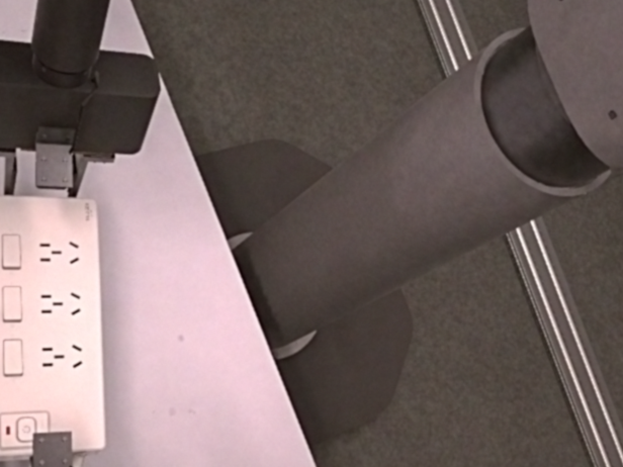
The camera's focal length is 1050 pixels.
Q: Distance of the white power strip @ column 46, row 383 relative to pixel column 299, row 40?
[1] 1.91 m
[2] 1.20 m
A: [2]
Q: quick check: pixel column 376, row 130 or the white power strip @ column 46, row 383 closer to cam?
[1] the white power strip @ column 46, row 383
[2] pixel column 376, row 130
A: [1]
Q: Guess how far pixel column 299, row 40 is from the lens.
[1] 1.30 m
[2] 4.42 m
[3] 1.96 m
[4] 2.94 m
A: [3]
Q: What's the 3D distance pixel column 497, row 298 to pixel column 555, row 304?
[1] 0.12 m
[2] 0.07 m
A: [1]
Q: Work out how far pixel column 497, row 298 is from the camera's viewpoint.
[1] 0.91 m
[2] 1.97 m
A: [2]
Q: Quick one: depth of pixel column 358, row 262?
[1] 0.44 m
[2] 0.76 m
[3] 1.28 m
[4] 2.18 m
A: [3]
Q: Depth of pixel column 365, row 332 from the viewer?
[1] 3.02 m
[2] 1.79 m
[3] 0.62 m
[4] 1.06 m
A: [2]
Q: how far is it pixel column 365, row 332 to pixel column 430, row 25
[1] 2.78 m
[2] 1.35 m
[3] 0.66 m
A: [3]
